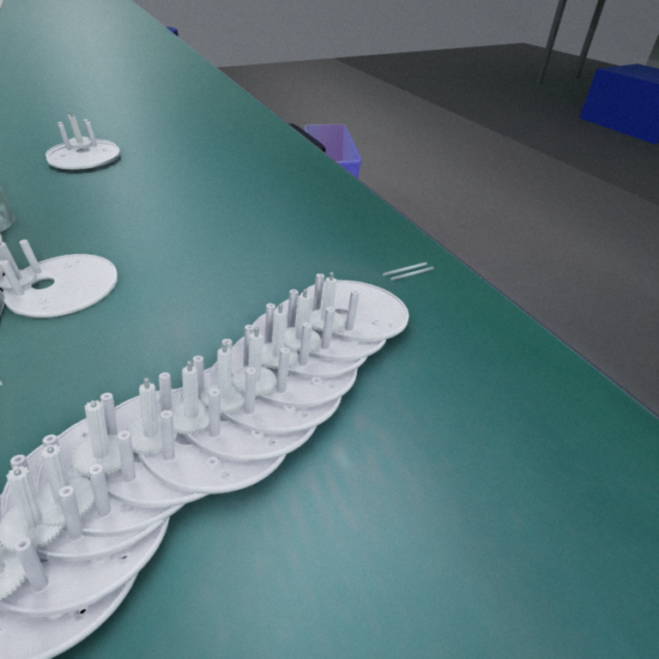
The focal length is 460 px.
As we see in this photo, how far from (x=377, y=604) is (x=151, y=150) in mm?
469

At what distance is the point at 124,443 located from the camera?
6.52 inches

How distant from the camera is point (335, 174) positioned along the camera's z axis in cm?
44.0

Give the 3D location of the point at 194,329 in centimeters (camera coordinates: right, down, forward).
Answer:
(-7.8, 0.0, 26.6)

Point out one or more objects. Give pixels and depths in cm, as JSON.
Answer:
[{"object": "white disc", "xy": [87, 278], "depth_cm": 29.8}]

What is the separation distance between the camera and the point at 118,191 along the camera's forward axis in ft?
1.31

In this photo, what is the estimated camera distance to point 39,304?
0.907ft

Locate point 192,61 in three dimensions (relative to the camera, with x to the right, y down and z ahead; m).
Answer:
(-0.238, -0.467, 0.798)

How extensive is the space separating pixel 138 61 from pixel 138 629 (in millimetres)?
888

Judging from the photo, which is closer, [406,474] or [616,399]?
[406,474]

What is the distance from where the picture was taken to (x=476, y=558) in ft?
0.56

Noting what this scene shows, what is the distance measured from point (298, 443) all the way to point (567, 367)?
155 mm

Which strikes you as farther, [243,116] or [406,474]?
[243,116]

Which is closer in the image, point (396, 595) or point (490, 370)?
point (396, 595)

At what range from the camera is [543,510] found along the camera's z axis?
18.7 centimetres

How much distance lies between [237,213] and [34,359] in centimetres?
19.1

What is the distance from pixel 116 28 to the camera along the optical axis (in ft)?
3.38

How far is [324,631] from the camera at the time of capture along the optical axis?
6.01 inches
